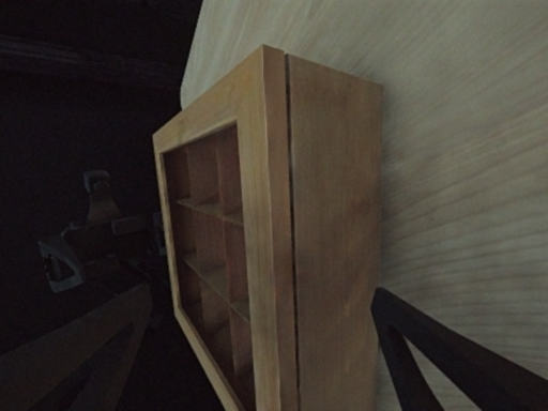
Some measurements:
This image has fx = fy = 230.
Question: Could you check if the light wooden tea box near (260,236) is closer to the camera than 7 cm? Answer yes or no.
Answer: No.

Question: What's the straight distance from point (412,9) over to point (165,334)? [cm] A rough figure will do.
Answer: 119 cm.

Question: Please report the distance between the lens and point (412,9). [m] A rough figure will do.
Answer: 0.12 m.

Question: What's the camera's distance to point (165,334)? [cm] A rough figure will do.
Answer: 98 cm.

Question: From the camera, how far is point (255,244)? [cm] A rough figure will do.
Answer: 11 cm.

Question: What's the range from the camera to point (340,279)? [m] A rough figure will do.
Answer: 0.13 m.

